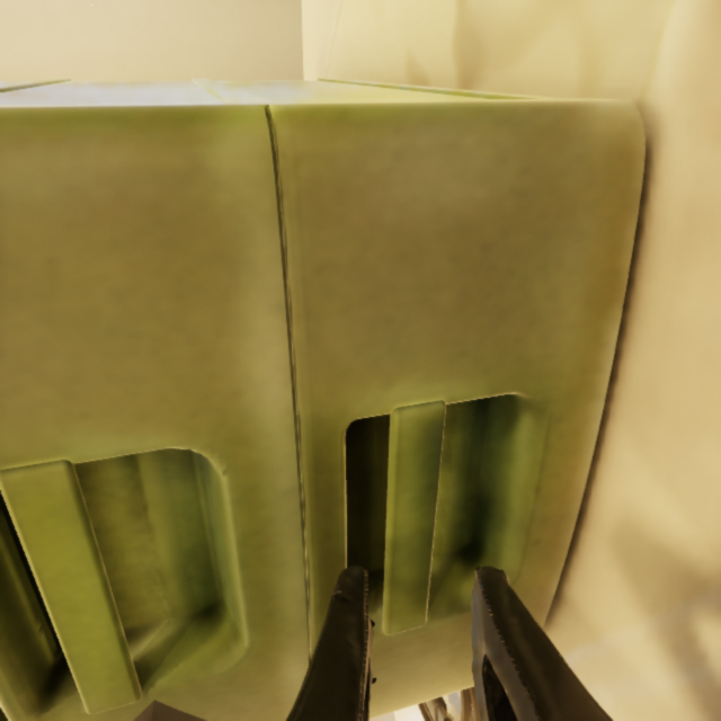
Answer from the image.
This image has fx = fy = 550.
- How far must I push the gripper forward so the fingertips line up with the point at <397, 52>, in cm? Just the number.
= 16.1
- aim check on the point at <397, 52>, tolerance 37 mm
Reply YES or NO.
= NO.
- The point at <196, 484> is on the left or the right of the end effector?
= left
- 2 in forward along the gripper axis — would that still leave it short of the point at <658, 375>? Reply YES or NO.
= NO.
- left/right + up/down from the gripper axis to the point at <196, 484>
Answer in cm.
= 4.4 to the left and 1.4 up
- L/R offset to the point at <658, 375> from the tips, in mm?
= 44 to the right
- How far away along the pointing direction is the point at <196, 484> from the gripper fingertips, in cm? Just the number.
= 1.3
